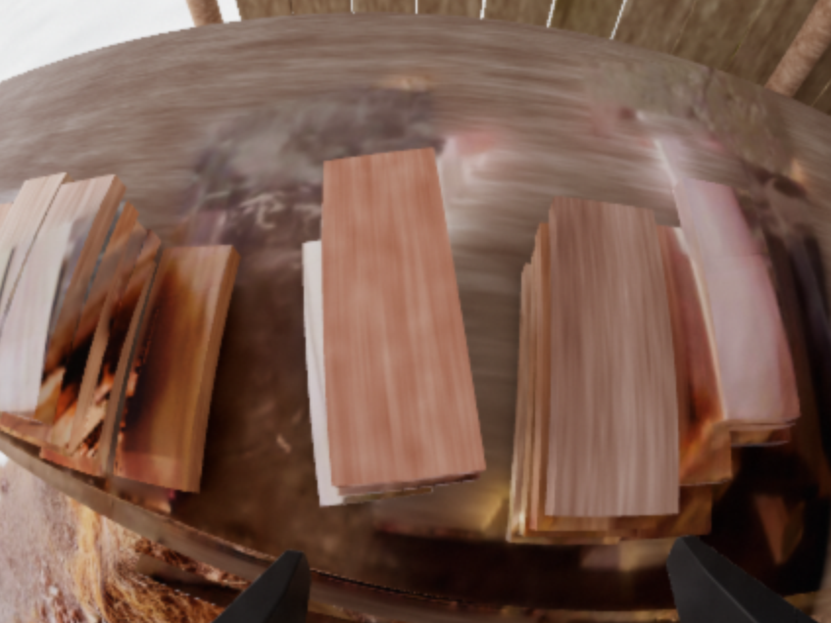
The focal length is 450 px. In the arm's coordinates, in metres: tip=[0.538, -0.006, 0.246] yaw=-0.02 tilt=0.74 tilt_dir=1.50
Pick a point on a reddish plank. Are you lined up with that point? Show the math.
Reddish plank: at (373, 224)
Spot straight below the gripper: (446, 523)
Offset right in the picture: about -0.047 m
Offset up in the picture: about 0.165 m
Picture right, in the arm's axes = (cos(yaw), sin(yaw)) = (cos(-0.02), sin(-0.02)) = (1.000, -0.020)
Picture up, in the arm's axes = (-sin(yaw), cos(yaw)) = (0.020, 1.000)
Move = offset right * picture right + offset up * picture up = -0.047 * (1.000, -0.020) + 0.165 * (0.020, 1.000) = (-0.044, 0.166) m
New position = tip + move = (0.538, -0.006) + (-0.044, 0.166) = (0.494, 0.160) m
Length of the move = sqrt((-0.044)^2 + 0.166^2) = 0.172 m
Lined up (within 0.02 m)? 0.172 >= 0.02, so no
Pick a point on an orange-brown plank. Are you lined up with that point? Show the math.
Orange-brown plank: at (163, 355)
Spot straight below the gripper: (446, 523)
Offset right in the picture: about -0.221 m
Offset up in the picture: about 0.109 m
Picture right, in the arm's axes = (cos(yaw), sin(yaw)) = (cos(-0.02), sin(-0.02)) = (1.000, -0.020)
Picture up, in the arm's axes = (-sin(yaw), cos(yaw)) = (0.020, 1.000)
Move = offset right * picture right + offset up * picture up = -0.221 * (1.000, -0.020) + 0.109 * (0.020, 1.000) = (-0.219, 0.113) m
New position = tip + move = (0.538, -0.006) + (-0.219, 0.113) = (0.319, 0.107) m
Length of the move = sqrt((-0.219)^2 + 0.113^2) = 0.246 m
Lined up (within 0.02 m)? 0.246 >= 0.02, so no
